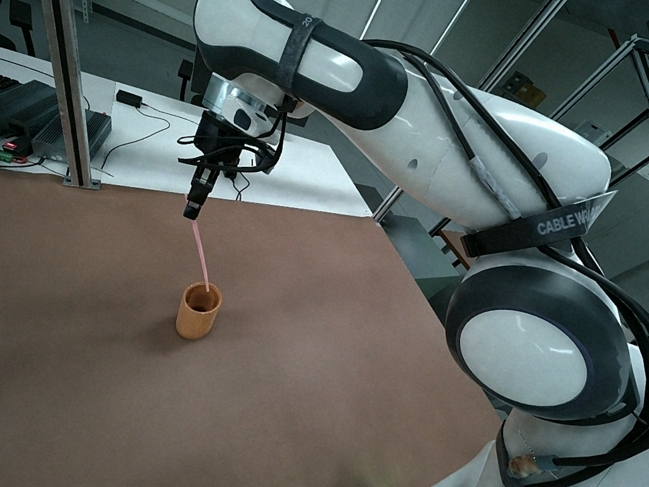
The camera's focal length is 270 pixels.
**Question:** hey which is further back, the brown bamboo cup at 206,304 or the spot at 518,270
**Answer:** the brown bamboo cup at 206,304

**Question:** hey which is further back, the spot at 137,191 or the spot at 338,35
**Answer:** the spot at 137,191

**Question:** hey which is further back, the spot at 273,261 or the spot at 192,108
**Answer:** the spot at 192,108

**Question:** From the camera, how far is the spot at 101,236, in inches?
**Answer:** 27.8 inches

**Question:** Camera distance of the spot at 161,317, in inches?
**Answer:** 25.4 inches

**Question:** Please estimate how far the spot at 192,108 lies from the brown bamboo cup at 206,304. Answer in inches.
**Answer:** 45.9 inches

